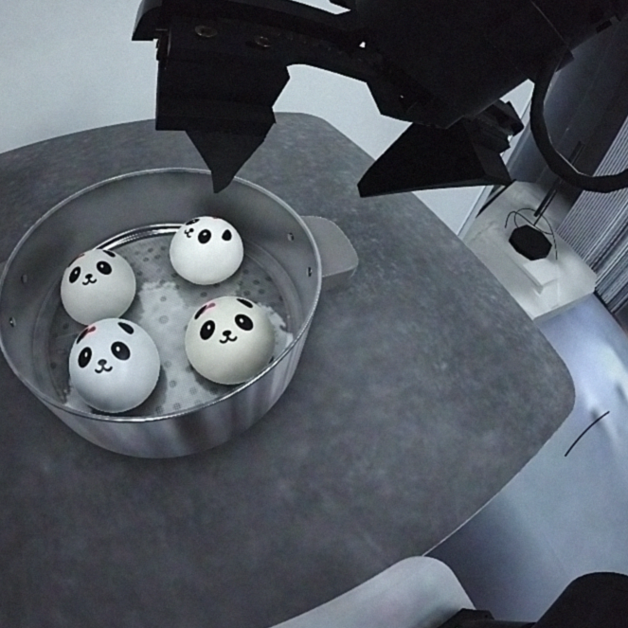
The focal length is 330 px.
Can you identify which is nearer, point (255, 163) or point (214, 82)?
point (214, 82)

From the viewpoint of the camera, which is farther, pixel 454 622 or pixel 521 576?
pixel 521 576

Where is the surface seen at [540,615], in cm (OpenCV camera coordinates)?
(78.6, 107.5, 62.8)

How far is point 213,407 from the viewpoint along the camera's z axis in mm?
154

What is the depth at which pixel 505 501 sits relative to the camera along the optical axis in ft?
3.030

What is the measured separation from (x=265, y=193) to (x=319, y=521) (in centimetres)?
26.1

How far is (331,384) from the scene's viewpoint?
0.265m

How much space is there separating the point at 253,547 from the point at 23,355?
20.6 centimetres

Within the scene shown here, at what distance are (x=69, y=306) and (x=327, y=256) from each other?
8.38 inches

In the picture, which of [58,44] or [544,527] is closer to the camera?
[58,44]

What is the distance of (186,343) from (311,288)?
0.102m

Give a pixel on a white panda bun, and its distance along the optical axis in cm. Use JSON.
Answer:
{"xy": [201, 257], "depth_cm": 26.7}

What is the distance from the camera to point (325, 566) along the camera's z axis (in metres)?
0.175

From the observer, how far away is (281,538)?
183 mm

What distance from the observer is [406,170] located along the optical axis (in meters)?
0.156

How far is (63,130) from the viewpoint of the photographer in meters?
0.452

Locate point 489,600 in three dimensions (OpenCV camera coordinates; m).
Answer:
(0.554, 0.929, 0.685)

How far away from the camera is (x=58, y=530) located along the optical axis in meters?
0.143
